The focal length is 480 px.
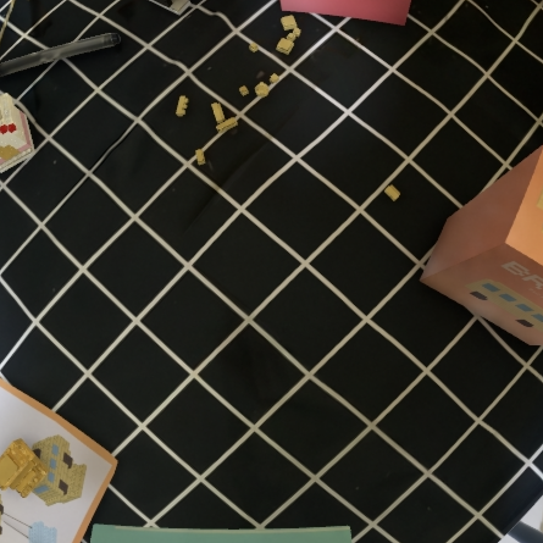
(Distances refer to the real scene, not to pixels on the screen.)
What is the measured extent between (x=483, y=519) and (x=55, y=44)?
0.406 meters

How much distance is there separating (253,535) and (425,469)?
0.497ft

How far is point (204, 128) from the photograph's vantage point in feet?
0.875

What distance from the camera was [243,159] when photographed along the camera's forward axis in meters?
0.263

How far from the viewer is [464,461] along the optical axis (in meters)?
0.239

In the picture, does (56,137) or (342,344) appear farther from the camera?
(56,137)

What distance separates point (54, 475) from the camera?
0.805 feet

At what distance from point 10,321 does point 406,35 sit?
301mm

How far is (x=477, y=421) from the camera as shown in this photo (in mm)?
241

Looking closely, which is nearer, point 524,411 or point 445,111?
point 524,411

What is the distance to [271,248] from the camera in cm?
25.7

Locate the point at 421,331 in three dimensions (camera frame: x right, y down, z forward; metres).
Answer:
(0.081, 0.031, 0.249)

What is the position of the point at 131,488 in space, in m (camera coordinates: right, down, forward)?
(-0.080, 0.123, 0.245)

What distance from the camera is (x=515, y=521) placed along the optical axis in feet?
0.765

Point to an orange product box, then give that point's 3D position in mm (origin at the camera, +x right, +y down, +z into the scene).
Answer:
[517, 253], at (83, -8, 147)

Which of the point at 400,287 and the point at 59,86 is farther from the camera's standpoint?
the point at 59,86

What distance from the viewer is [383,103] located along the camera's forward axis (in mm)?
264

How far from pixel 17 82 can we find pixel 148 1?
0.338 ft
